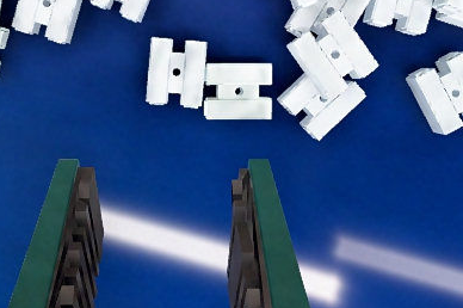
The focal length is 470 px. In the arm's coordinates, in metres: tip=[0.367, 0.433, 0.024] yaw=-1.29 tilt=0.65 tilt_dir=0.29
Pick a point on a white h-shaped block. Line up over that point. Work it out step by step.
White h-shaped block: at (214, 109)
Going straight down, the gripper lands at: (169, 159)
Error right in the picture ≈ 0.013 m
Error up in the picture ≈ 0.017 m
Picture right, in the arm's axes = (cos(yaw), sin(yaw)) = (cos(-1.29), sin(-1.29)) = (0.277, -0.961)
Picture up, in the arm's axes = (-sin(yaw), cos(yaw)) = (0.961, 0.277)
Move = error right × picture right + error up × picture up = 0.013 × (0.277, -0.961) + 0.017 × (0.961, 0.277) = (0.020, -0.008) m
Target = tip + move = (0.367, 0.433) + (0.020, -0.008) = (0.387, 0.425) m
Length of the move = √(0.020² + (-0.008)²) = 0.022 m
Lined up to begin with (within 0.02 m)? 0.022 ≥ 0.02, so no
